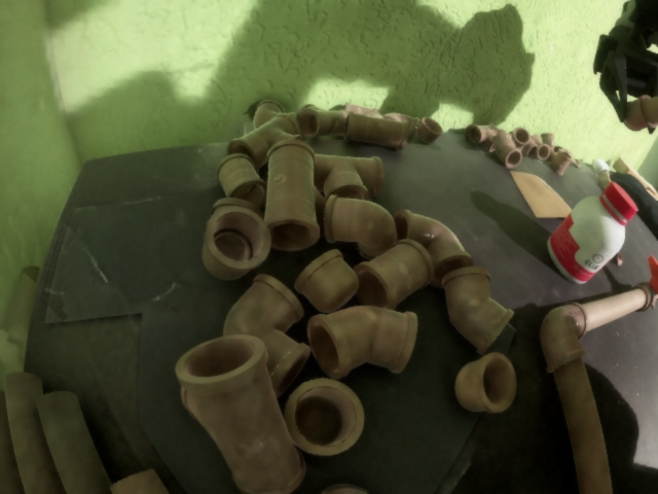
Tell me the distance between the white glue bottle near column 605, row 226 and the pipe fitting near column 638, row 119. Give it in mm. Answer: 128
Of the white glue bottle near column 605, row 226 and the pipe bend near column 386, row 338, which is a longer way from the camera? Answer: white glue bottle
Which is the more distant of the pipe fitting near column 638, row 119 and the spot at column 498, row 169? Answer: spot at column 498, row 169
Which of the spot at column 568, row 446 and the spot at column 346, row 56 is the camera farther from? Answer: spot at column 346, row 56
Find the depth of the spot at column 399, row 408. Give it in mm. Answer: 151
